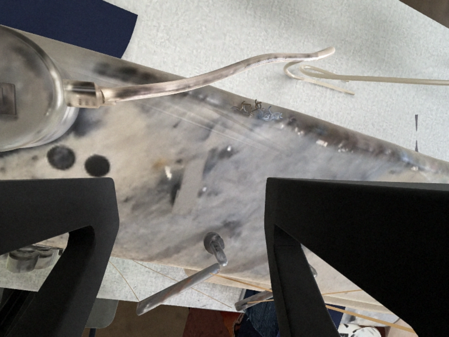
(1) fingertips to the spot at pixel (118, 206), forward component along the gripper's pointing direction only? (Unit: m)
Solution: 0.054
(2) fingertips to the spot at pixel (5, 116), forward component along the gripper's pointing direction only? (Unit: m)
Solution: 0.019
(3) fingertips to the spot at pixel (216, 167), forward component along the gripper's pointing direction only? (Unit: m)
Solution: 0.069
(4) Is the gripper pointing at the spot at pixel (216, 167) tightly enough, meaning within 0.03 m?
Solution: yes
